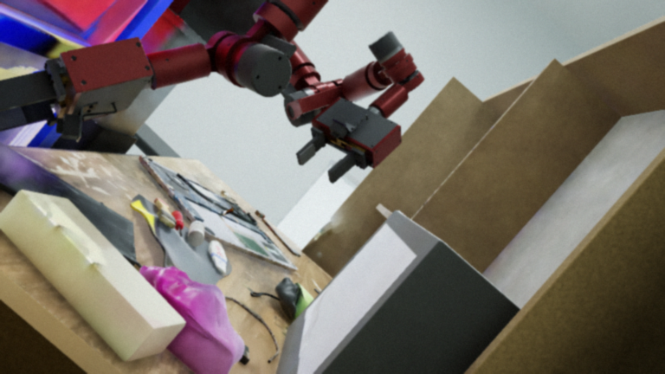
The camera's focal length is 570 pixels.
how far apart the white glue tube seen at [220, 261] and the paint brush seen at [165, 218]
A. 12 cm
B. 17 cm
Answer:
A
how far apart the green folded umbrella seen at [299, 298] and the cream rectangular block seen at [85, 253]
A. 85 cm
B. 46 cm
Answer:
B
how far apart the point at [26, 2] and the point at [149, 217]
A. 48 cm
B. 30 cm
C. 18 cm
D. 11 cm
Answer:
B
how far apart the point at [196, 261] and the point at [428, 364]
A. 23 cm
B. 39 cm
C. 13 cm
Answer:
B
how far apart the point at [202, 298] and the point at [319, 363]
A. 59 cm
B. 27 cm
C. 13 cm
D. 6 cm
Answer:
C
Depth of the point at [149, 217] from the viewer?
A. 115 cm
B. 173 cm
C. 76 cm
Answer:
C
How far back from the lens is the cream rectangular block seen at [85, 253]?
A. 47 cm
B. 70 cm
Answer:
A
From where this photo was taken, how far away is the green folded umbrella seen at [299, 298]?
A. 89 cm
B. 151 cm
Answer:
A
